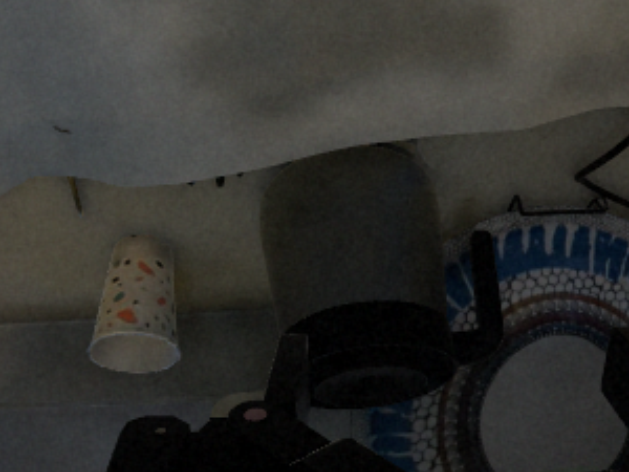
Out of the patterned paper cup seen at column 145, row 315 and pixel column 36, row 445, the one further from the camera is pixel column 36, row 445.
Given pixel column 231, row 334 and pixel column 476, row 198, the farther one from the lens is pixel column 231, row 334.
The depth of pixel column 619, row 238 is 54.9 centimetres.
Looking at pixel column 55, row 368 and pixel column 114, row 51, what sits nearer the lens is pixel column 114, row 51.
The estimated distance from pixel column 231, row 334 to the patterned paper cup seen at column 145, row 315 is 19.0 centimetres.
